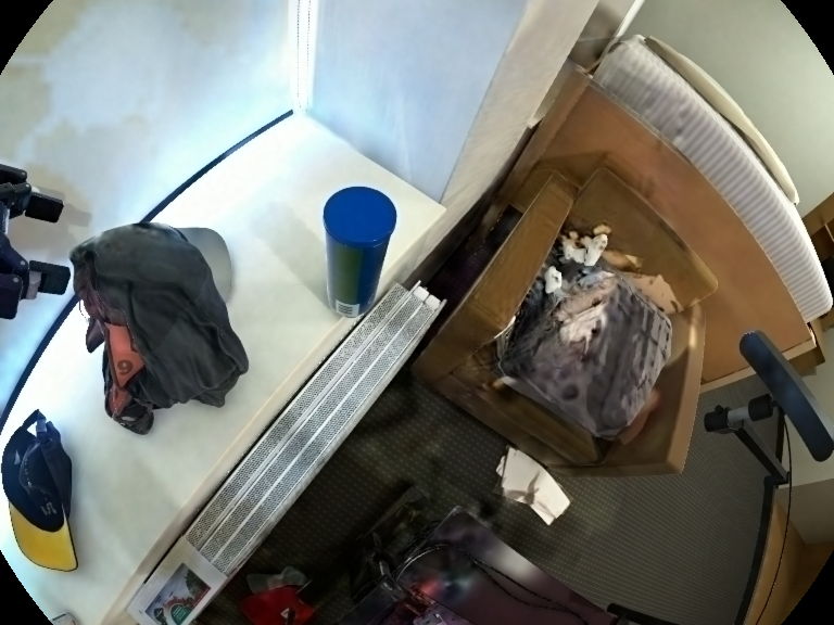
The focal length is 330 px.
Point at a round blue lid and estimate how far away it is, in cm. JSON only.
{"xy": [343, 209], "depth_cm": 32.8}
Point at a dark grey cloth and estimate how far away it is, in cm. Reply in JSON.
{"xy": [114, 273], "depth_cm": 19.4}
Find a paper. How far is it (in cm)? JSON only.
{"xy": [531, 480], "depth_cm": 121.5}
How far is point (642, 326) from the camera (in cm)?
79.8
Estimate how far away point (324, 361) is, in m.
0.647
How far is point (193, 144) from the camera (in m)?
0.442
